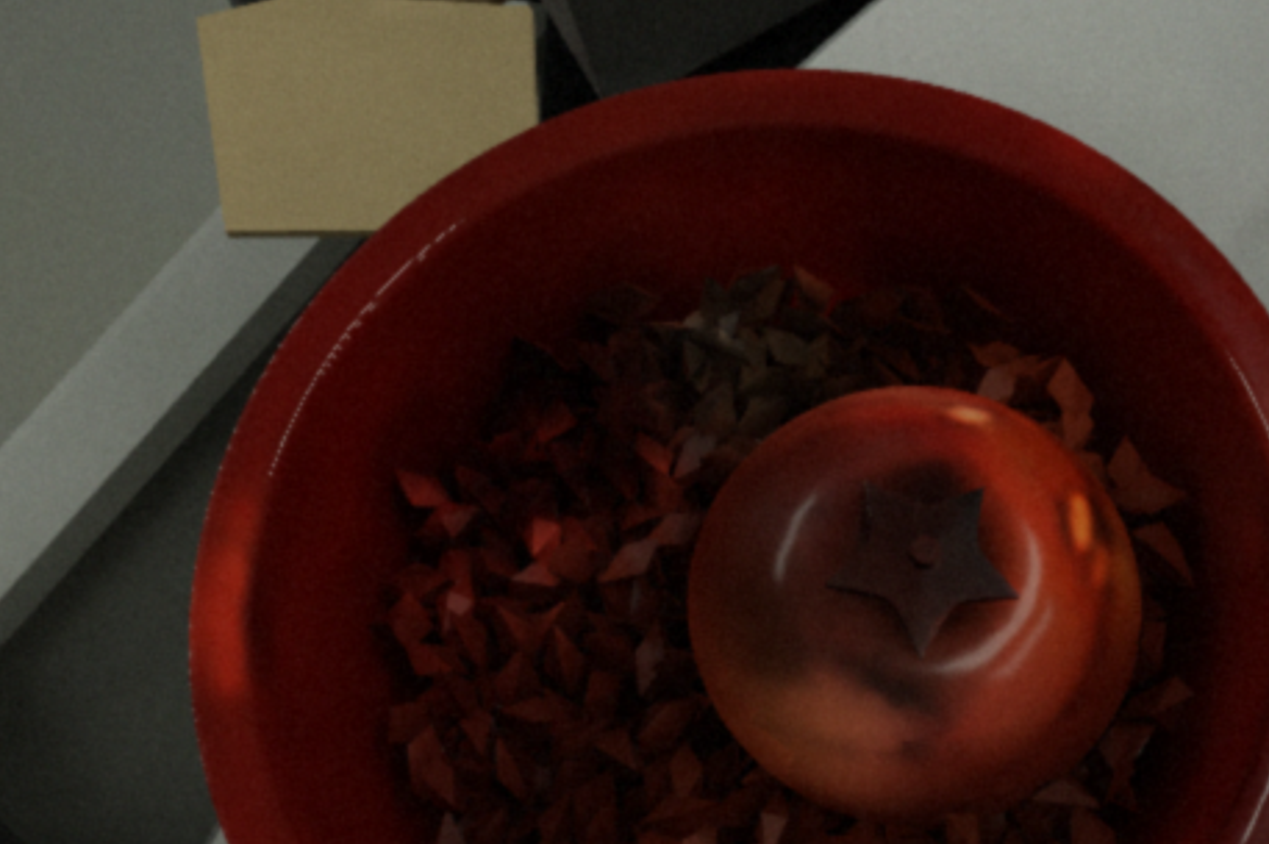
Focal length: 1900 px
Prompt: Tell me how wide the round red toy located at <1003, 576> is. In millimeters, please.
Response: Measured across, the round red toy located at <1003, 576> comes to 62 millimetres.

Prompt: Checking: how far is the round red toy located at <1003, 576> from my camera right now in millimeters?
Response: The round red toy located at <1003, 576> sits 255 millimetres from the camera.

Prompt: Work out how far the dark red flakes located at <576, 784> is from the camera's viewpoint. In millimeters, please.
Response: Along the camera's viewing axis, the dark red flakes located at <576, 784> is 286 millimetres out.

